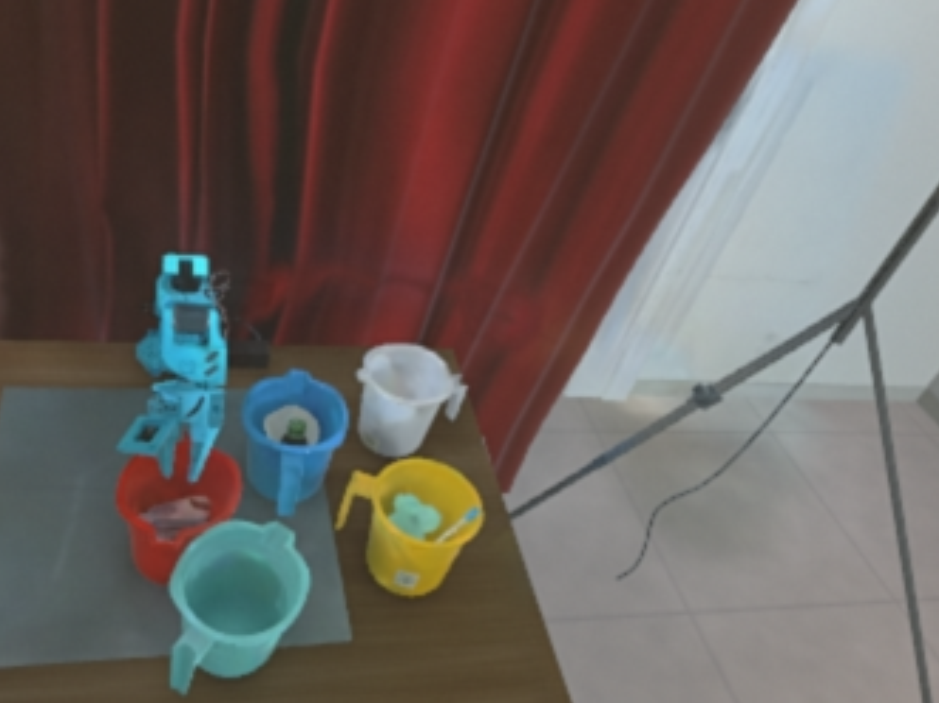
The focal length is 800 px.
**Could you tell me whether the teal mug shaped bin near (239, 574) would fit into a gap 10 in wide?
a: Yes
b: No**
a

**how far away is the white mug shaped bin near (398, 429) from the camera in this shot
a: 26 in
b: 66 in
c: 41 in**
c

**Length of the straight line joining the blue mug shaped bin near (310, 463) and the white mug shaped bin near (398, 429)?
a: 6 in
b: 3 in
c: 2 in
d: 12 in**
a

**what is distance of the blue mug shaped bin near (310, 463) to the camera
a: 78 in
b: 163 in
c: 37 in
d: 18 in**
c

